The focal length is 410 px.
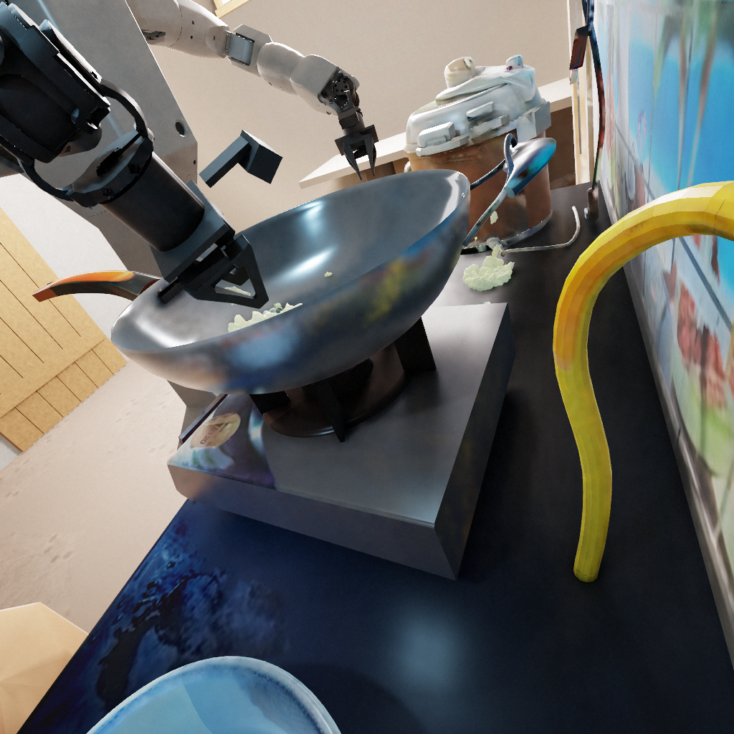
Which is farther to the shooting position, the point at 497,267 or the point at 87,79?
the point at 497,267

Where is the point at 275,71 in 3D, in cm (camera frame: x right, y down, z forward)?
(-24.5, -79.4, 111.0)

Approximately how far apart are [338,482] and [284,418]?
11.9cm

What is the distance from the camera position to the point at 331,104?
40.76 inches

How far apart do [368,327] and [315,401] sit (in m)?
0.196

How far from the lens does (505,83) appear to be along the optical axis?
2.331ft

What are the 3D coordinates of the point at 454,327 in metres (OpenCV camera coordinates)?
(0.101, -0.045, 0.475)

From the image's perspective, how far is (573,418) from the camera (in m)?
0.251

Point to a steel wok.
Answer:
[423, 239]

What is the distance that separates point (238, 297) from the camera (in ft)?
1.286

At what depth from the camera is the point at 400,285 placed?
26.5 cm

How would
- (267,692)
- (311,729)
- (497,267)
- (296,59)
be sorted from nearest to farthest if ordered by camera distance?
(311,729) → (267,692) → (497,267) → (296,59)

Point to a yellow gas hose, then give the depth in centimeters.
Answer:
(609, 251), 18.3 centimeters

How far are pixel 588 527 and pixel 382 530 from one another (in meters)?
0.150

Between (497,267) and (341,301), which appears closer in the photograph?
(341,301)

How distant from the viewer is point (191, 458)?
17.48 inches

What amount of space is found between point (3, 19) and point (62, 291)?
1.051ft

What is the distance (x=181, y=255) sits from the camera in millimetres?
331

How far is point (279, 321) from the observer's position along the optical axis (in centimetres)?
24.3
